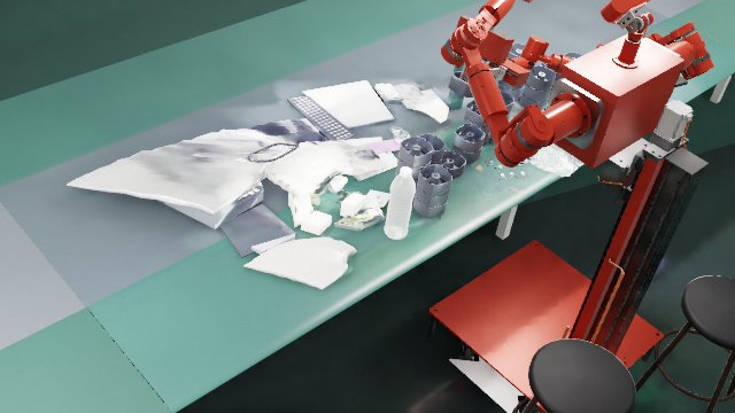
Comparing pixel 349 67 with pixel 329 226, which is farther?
pixel 349 67

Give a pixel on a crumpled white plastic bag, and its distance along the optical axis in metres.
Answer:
(308, 173), 2.326 metres

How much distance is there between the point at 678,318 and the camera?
3182 millimetres

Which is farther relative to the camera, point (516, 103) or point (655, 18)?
point (655, 18)

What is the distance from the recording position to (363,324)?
300.3 cm

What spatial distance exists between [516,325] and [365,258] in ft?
2.491

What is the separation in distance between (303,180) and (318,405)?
835mm

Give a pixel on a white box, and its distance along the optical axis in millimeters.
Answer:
(310, 225), 2245 millimeters

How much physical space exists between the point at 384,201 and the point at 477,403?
867 millimetres

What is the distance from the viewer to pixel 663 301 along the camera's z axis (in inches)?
127.64

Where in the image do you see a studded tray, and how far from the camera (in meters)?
(318, 114), 2.668 meters

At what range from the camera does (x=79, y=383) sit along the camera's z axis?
72.25 inches

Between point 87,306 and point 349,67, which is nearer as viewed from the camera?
point 87,306

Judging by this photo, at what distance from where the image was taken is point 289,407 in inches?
106.69

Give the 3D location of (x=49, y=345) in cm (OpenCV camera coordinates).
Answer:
(-72.6, 31.9, 190.2)

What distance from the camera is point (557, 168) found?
2.583 metres

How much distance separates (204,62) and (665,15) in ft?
6.269

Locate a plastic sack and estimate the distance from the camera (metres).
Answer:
[244,157], 2.350 metres

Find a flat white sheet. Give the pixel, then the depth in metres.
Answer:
[314, 262], 2.145 metres

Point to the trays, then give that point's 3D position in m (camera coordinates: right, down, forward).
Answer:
[237, 209], at (-0.355, 0.008, 2.266)

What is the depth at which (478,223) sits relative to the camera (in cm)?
236.5

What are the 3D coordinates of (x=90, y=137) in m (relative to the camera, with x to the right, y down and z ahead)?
(-0.827, -0.207, 2.480)

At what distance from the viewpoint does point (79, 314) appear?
1.976 metres
